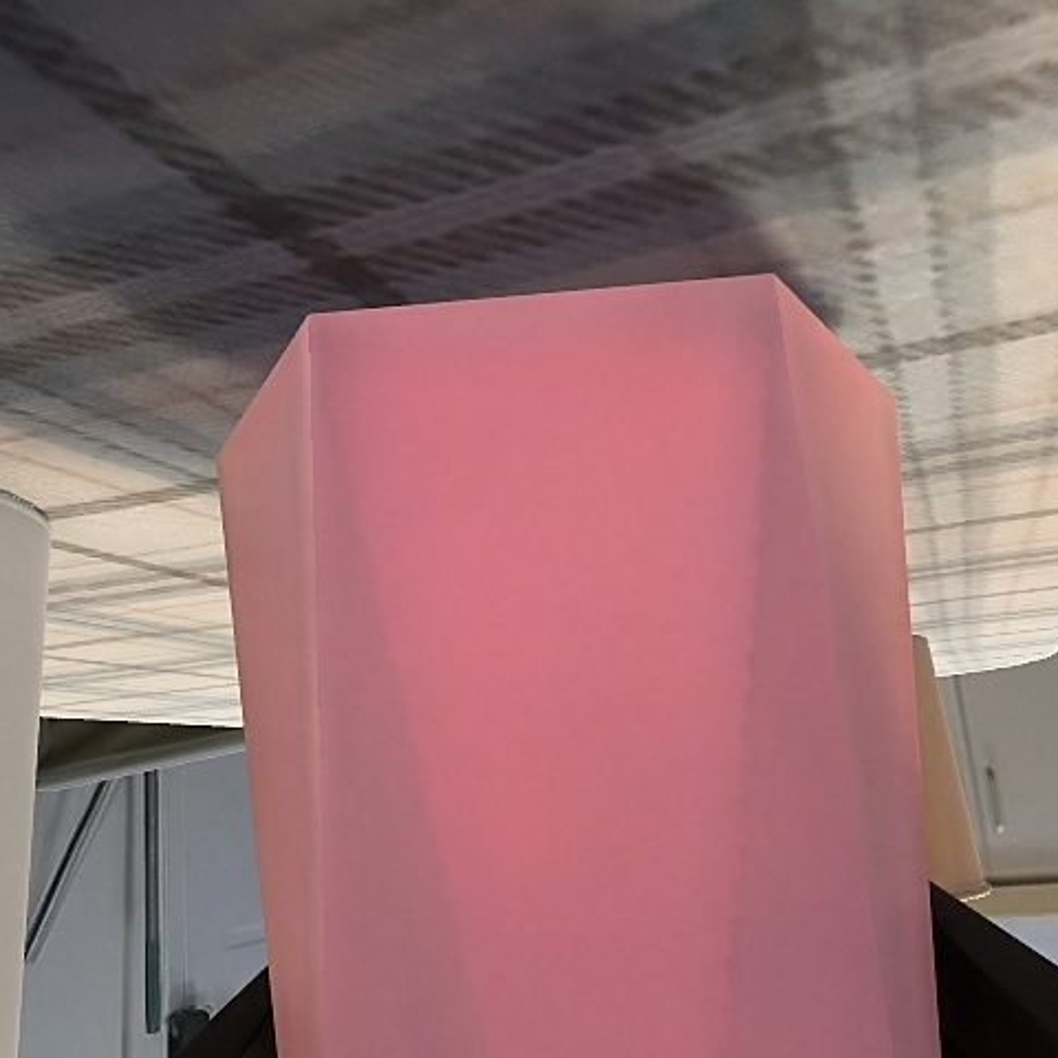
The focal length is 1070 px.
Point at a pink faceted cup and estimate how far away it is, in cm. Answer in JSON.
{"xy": [697, 613], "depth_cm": 7.9}
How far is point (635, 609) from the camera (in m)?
0.08
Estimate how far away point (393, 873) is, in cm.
7.8
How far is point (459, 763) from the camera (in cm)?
7.7
